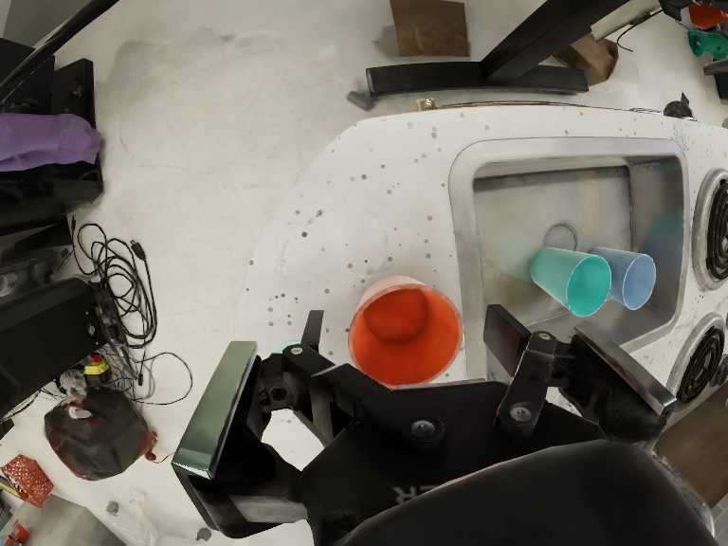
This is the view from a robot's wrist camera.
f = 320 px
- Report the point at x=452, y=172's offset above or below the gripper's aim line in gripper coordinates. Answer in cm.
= up: 7.4
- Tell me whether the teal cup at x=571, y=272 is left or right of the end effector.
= right
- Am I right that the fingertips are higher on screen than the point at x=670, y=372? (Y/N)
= Y
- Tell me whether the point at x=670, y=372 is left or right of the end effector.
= right
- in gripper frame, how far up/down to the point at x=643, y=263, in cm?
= up: 1.4
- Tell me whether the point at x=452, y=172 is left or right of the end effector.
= right
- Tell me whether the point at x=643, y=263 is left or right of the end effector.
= right
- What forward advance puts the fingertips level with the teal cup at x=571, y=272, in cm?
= 2.7
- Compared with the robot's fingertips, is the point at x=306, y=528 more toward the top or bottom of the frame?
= bottom
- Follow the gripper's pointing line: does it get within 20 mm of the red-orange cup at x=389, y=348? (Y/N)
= N
